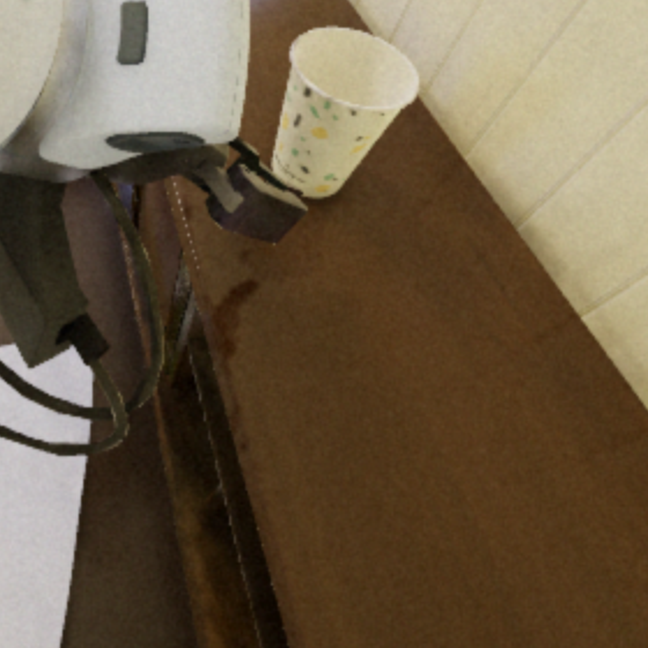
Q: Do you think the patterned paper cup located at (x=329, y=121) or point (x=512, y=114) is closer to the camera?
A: patterned paper cup located at (x=329, y=121)
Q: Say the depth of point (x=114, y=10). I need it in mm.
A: 141
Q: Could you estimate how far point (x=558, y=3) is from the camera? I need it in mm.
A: 413
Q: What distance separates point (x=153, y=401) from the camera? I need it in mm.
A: 564
